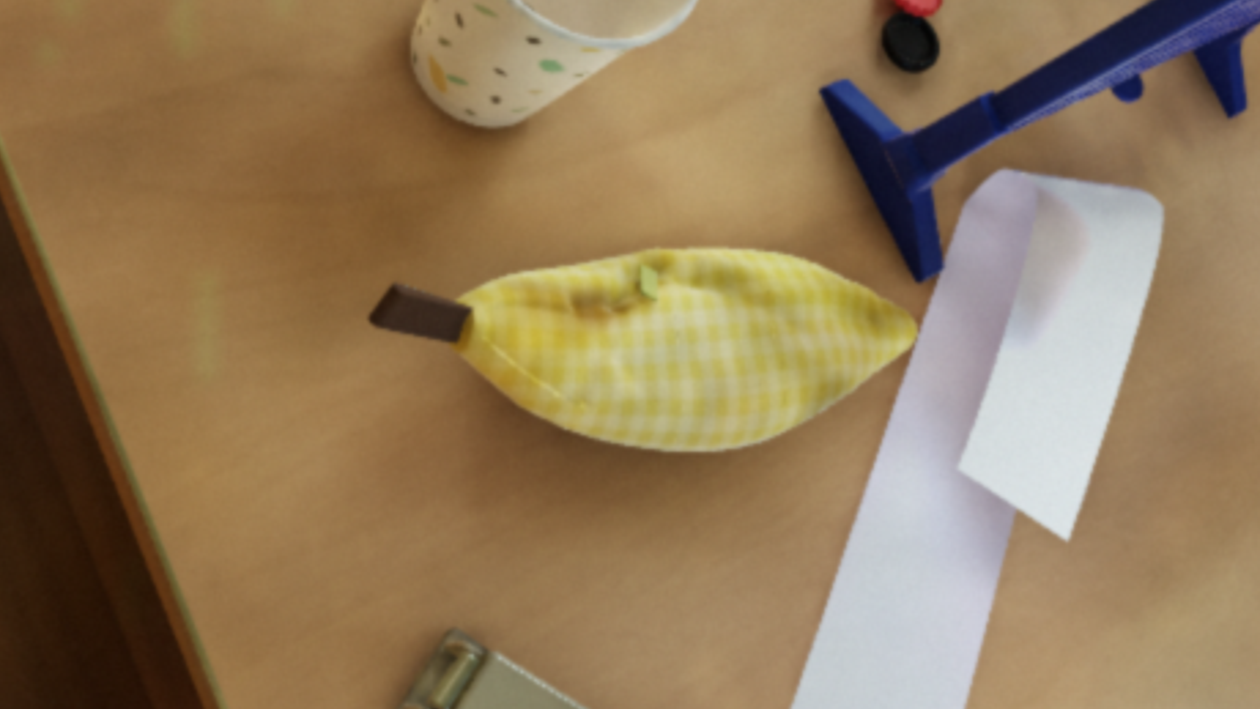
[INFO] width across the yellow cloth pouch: 2.9 inches.
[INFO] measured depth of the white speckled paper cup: 17.4 inches.
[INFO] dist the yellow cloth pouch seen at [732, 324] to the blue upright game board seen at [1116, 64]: 6.8 inches.
